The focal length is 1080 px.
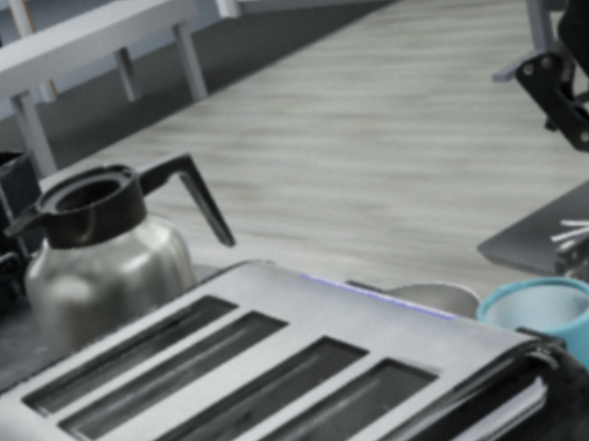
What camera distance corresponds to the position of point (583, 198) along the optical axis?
4.609 feet

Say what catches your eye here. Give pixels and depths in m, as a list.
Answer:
- steel coffee carafe (107,274): 0.963 m

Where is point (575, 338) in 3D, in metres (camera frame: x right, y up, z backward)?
(0.182, -0.077, -0.720)

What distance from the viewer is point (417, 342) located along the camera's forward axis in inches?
20.94

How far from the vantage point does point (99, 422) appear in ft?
1.868

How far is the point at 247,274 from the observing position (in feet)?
2.179

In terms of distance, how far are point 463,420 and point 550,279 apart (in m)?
0.335

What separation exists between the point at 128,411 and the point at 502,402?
20.8 centimetres

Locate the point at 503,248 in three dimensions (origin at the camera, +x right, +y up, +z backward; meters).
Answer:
(0.251, -0.035, -1.330)

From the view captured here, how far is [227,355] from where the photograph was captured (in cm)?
61.6

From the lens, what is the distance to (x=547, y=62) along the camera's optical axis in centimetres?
57.9

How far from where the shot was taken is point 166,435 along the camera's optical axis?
0.512 m

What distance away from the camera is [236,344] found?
2.027 feet
